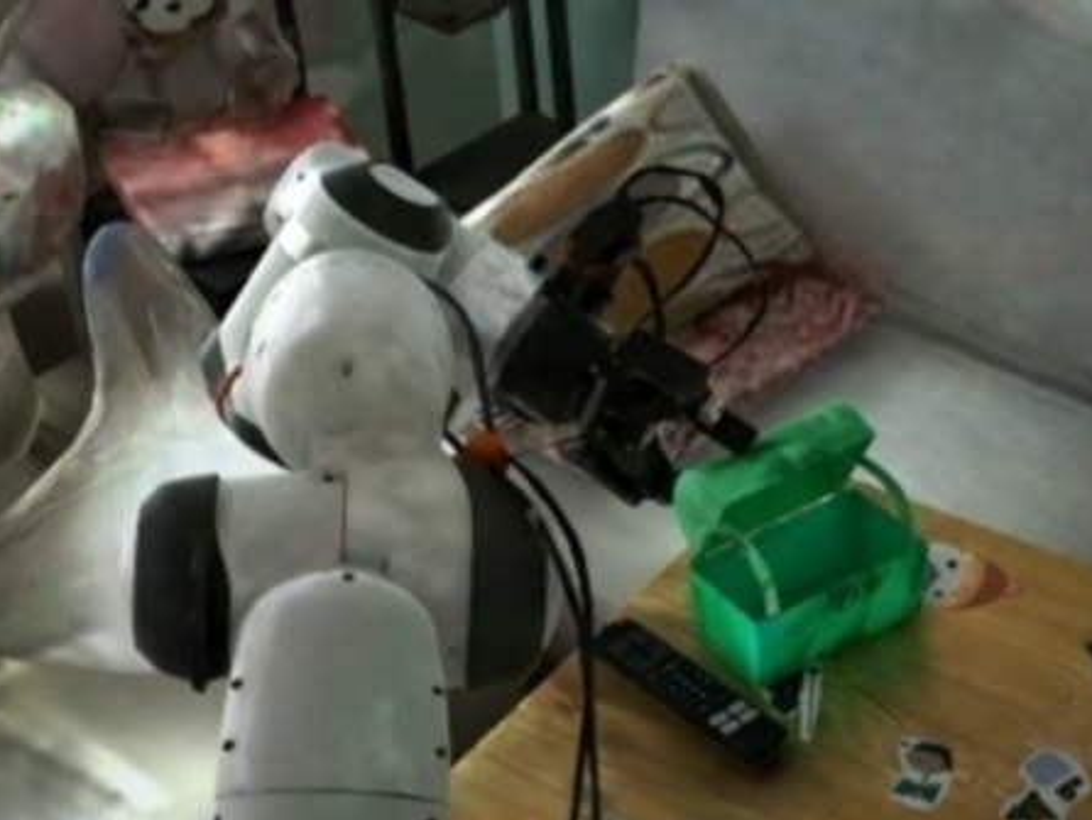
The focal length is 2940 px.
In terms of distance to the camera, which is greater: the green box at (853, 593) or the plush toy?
Of the green box at (853, 593) and the plush toy, the more remote from the camera is the plush toy.

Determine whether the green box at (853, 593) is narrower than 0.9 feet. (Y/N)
Y.

